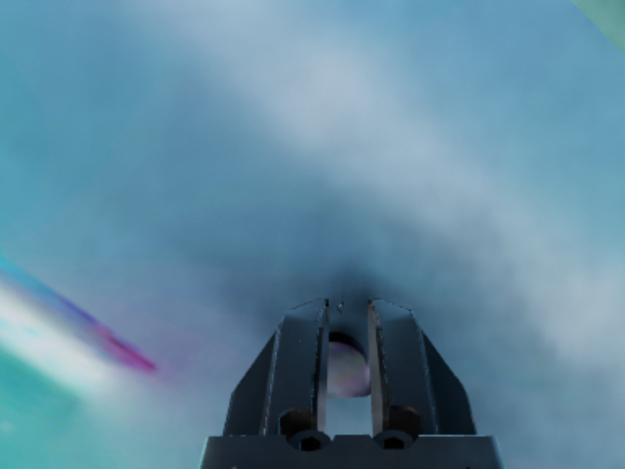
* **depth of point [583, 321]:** 6.5 inches
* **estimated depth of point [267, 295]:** 6.6 inches
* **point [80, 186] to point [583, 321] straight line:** 4.9 inches
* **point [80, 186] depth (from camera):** 6.2 inches
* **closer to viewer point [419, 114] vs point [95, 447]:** point [419, 114]
